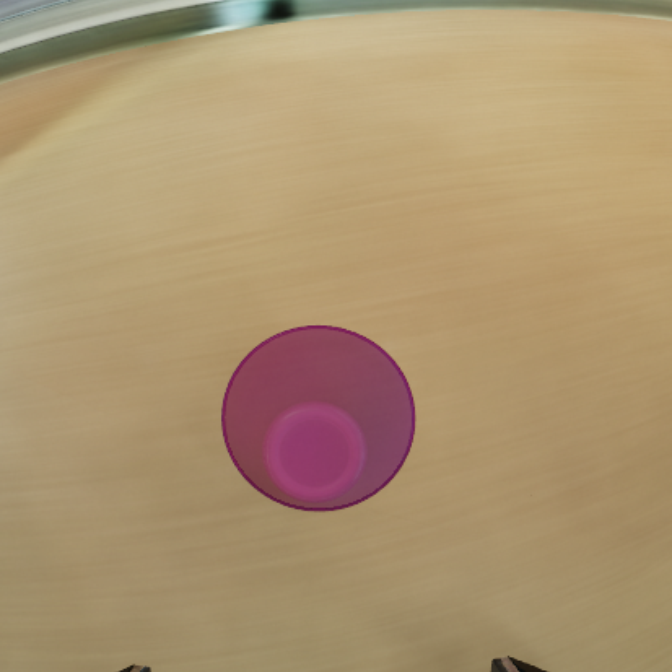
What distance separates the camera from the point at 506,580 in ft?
0.864

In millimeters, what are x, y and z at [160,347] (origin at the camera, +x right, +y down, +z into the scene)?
(-103, 7, 305)

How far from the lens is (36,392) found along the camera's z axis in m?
0.288

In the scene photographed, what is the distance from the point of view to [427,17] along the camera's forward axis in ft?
1.482

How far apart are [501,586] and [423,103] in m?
0.348

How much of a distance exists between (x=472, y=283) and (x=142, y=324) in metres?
0.206

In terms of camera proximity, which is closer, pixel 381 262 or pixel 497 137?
pixel 381 262

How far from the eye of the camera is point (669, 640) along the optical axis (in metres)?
0.248

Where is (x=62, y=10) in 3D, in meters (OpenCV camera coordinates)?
(-0.243, -0.291, 0.377)

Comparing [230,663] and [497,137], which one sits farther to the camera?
[497,137]

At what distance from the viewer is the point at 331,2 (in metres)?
0.454

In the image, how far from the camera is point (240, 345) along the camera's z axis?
1.013 ft

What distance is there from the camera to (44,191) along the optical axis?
34.7 centimetres

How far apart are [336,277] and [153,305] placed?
0.114 metres

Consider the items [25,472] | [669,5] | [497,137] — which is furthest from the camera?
[669,5]

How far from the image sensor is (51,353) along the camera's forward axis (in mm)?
299

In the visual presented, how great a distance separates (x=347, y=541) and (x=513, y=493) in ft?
0.313
